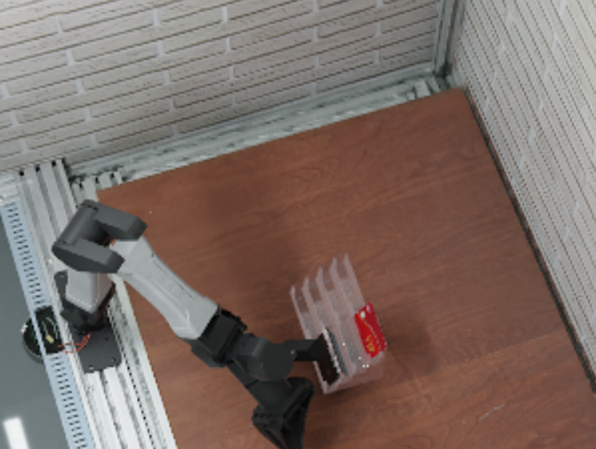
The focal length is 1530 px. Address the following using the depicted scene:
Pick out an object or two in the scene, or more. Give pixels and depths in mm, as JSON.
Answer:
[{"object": "clear plastic holder", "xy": [333, 304], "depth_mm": 2589}]

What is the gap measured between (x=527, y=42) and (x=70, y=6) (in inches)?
28.42

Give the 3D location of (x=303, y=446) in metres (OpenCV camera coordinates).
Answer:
(0.010, 0.368, 2.524)

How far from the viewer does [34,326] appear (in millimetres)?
2622

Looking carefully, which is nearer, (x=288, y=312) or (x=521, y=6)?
(x=521, y=6)

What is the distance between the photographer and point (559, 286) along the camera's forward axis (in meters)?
2.646

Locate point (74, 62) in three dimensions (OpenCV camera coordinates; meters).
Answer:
(-0.364, -0.263, 2.520)

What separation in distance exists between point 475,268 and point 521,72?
0.361 metres

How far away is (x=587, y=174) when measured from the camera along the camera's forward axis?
2359mm

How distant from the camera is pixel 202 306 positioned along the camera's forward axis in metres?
2.315

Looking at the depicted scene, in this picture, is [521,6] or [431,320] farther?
[431,320]

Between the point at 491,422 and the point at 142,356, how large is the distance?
606 mm

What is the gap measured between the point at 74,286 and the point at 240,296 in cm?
33.4

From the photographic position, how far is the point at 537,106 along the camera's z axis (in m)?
2.499

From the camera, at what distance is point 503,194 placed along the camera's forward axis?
273.6 cm

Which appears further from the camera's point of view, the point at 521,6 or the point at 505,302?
the point at 505,302

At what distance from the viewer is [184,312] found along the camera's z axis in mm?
2296

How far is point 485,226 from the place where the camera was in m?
2.707
